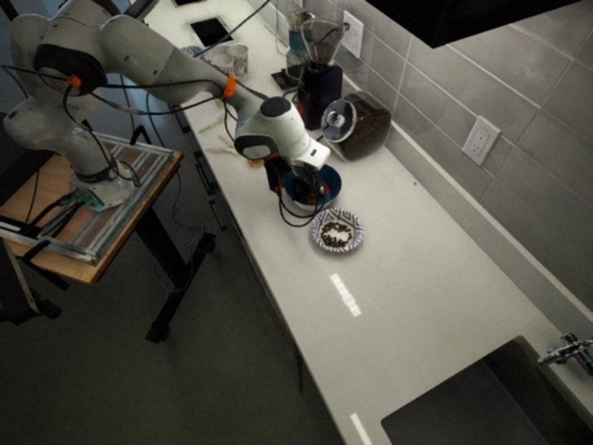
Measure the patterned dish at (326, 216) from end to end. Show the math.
Actual size ≈ 14.9 cm
Opposite edges: (311, 229), (363, 229)
Size in the image = 363 − 311 = 52 px
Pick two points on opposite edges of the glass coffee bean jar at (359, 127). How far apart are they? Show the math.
Actual size ≈ 21.8 cm
Opposite edges: (345, 161), (373, 96)
Size in the image = √((373 − 345)² + (161 − 96)²) = 71 px
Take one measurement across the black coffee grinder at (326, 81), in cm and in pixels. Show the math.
Actual size ≈ 14.7 cm
Opposite edges: (299, 80), (342, 82)
Size in the image = √((342 − 299)² + (82 − 80)²) = 43 px
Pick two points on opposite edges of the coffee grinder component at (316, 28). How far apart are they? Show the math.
Actual size ≈ 13.5 cm
Opposite edges: (301, 28), (345, 28)
Size in the image = 345 − 301 = 44 px
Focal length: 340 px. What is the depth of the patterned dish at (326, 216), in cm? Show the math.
Depth = focal length × actual size ÷ size in the image = 340 × 14.9 ÷ 52 = 97.4 cm
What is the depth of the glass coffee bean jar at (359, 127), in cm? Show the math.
Depth = focal length × actual size ÷ size in the image = 340 × 21.8 ÷ 71 = 104.4 cm
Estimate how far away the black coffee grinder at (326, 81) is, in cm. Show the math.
Depth = focal length × actual size ÷ size in the image = 340 × 14.7 ÷ 43 = 116.2 cm
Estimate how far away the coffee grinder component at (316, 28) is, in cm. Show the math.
Depth = focal length × actual size ÷ size in the image = 340 × 13.5 ÷ 44 = 104.3 cm
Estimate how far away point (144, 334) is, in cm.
174.3
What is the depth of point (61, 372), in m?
1.648
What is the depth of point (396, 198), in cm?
108.6
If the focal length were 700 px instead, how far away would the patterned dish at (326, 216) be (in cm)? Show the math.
Depth = focal length × actual size ÷ size in the image = 700 × 14.9 ÷ 52 = 200.6 cm
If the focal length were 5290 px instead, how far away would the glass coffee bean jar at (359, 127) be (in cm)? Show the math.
Depth = focal length × actual size ÷ size in the image = 5290 × 21.8 ÷ 71 = 1624.3 cm
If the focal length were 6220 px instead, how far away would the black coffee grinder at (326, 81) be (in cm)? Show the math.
Depth = focal length × actual size ÷ size in the image = 6220 × 14.7 ÷ 43 = 2126.4 cm
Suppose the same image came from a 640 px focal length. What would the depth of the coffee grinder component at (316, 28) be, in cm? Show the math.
Depth = focal length × actual size ÷ size in the image = 640 × 13.5 ÷ 44 = 196.4 cm
